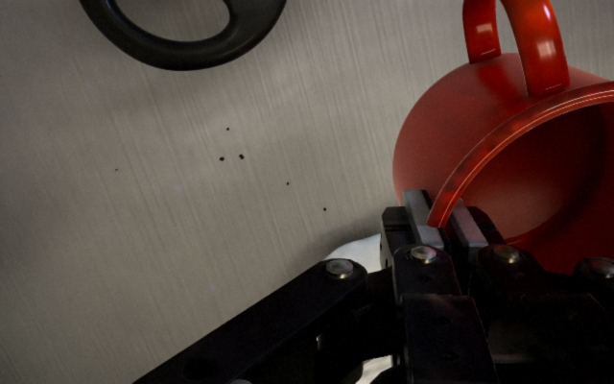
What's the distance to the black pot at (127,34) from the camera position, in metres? 0.216 m
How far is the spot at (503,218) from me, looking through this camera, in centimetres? 22.8 cm
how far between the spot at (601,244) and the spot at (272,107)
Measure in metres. 0.198 m
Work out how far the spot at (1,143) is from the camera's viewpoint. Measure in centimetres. 34.5 cm
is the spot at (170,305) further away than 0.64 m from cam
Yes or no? no
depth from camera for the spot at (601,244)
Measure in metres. 0.205 m
